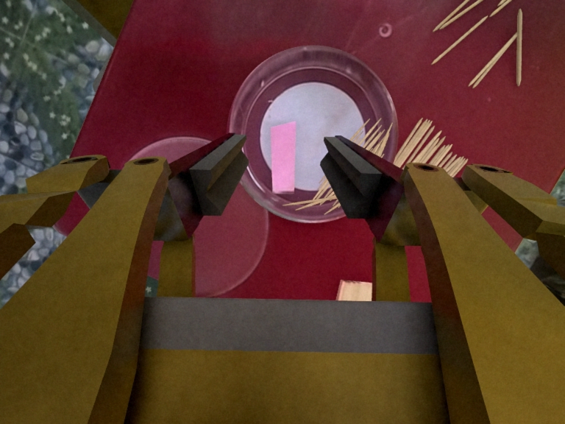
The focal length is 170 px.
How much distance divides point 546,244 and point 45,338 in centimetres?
6.2

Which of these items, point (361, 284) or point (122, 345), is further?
point (361, 284)

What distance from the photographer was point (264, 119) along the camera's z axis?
5.92 inches

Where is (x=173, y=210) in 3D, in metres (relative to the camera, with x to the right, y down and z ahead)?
(-0.034, 0.000, 0.052)

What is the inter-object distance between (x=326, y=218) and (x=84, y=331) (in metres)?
0.147

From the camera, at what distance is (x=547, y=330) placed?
1.4cm

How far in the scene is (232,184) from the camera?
0.287 feet

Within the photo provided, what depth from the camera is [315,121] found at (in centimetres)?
15.1

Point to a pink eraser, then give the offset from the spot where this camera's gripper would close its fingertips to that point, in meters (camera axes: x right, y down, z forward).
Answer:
(288, 137), offset (0.003, -0.017, 0.018)

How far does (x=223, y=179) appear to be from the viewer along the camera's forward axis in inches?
3.20

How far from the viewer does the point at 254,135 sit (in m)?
0.151

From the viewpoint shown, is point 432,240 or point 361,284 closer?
point 432,240

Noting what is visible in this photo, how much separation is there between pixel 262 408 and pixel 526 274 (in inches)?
1.23

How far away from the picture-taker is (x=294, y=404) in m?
0.014

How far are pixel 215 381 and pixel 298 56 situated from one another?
19.6 cm

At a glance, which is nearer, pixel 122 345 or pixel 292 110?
pixel 122 345

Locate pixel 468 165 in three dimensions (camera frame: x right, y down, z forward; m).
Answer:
(0.056, -0.014, 0.051)

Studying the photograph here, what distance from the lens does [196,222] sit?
0.212 ft
